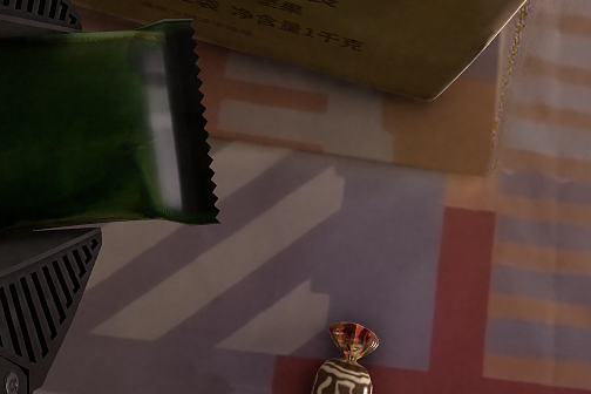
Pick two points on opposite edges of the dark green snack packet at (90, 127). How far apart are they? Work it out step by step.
Actual span ≈ 4.4 cm
Edge pixels: (85, 31), (96, 223)
Span in the image = sqrt((96 - 85)^2 + (223 - 31)^2) = 192 px
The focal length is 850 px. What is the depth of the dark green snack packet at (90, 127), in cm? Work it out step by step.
Distance from the camera = focal length * actual span / span in the image = 850 * 4.4 / 192 = 19.5 cm
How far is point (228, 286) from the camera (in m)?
0.37
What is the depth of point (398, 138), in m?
0.39
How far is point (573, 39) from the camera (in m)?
0.42
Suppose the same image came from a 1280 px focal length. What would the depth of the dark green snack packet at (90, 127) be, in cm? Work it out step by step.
Distance from the camera = focal length * actual span / span in the image = 1280 * 4.4 / 192 = 29.3 cm
